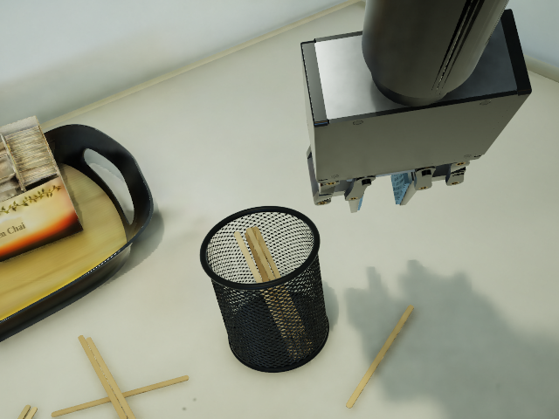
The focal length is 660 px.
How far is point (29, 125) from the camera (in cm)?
75.3
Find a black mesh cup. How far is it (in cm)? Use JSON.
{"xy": [251, 318], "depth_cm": 48.1}
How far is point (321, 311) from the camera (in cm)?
51.5
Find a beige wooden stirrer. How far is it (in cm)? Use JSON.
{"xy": [400, 325], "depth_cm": 53.3}
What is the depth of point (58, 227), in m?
0.671
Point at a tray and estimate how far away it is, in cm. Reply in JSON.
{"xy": [75, 264], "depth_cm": 65.1}
